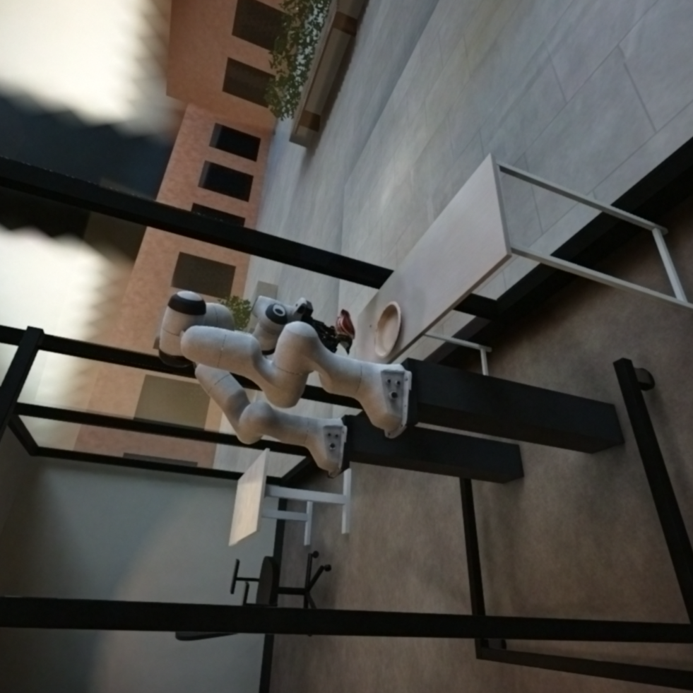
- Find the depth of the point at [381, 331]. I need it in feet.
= 6.1
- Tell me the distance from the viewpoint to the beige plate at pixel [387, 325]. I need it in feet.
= 5.9
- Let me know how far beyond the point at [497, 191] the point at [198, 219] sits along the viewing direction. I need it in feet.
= 1.7
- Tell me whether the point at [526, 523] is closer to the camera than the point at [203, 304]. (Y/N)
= N.
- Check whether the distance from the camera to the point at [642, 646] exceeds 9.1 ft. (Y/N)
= N.
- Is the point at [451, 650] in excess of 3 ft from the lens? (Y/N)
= Y.
